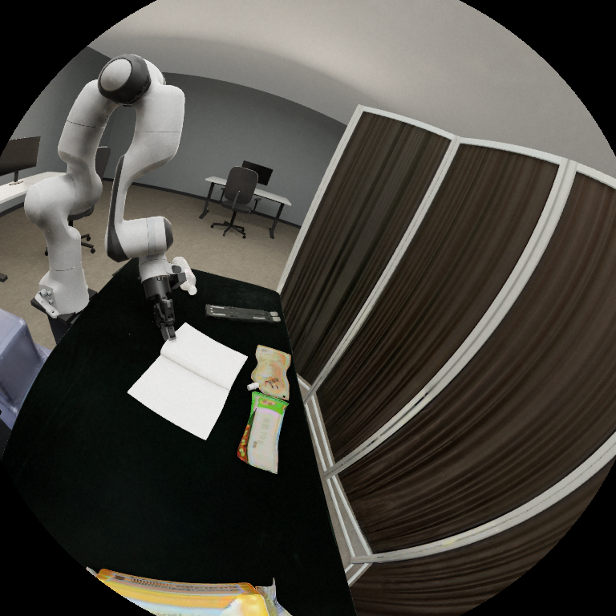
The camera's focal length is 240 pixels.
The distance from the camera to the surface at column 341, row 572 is 249mm.
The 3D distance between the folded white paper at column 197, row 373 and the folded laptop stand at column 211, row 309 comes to 281mm.
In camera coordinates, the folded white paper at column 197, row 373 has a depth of 540mm.
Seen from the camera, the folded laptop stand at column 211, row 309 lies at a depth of 764mm.
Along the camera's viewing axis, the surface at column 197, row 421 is 442mm out.
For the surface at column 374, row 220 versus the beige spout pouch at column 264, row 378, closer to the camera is the beige spout pouch at column 264, row 378.
